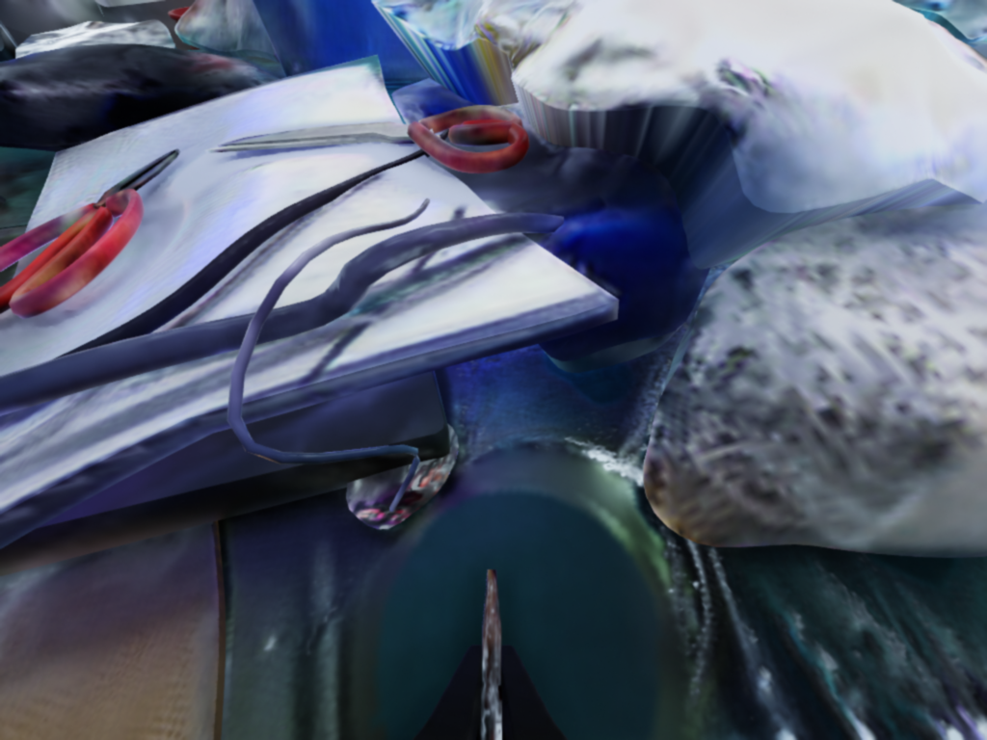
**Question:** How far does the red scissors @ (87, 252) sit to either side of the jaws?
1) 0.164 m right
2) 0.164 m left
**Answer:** 2

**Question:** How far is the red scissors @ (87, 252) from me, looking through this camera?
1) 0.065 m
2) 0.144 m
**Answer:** 2

